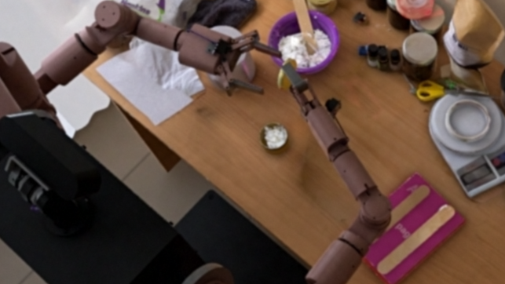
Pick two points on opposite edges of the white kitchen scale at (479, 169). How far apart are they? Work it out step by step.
True span ≈ 22.4 cm
Edges: (447, 94), (502, 181)
Span in the image = √((502 - 447)² + (181 - 94)²) = 103 px
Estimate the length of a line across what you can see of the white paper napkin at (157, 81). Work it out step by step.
True span ≈ 18.8 cm
Edges: (128, 50), (182, 108)
Span in the image = √((182 - 128)² + (108 - 50)²) = 79 px
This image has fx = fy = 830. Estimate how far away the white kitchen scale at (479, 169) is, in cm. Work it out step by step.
Distance from the camera = focal length × true span / span in the image = 830 × 22.4 / 103 = 180.5 cm
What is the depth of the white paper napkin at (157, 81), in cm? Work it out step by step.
Distance from the camera = focal length × true span / span in the image = 830 × 18.8 / 79 = 197.5 cm
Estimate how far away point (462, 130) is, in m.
1.78
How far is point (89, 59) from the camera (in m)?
1.68
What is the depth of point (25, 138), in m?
1.08
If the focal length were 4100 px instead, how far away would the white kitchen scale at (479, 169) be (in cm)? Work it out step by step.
Distance from the camera = focal length × true span / span in the image = 4100 × 22.4 / 103 = 891.7 cm
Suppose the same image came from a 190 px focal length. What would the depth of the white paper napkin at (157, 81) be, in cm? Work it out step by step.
Distance from the camera = focal length × true span / span in the image = 190 × 18.8 / 79 = 45.2 cm
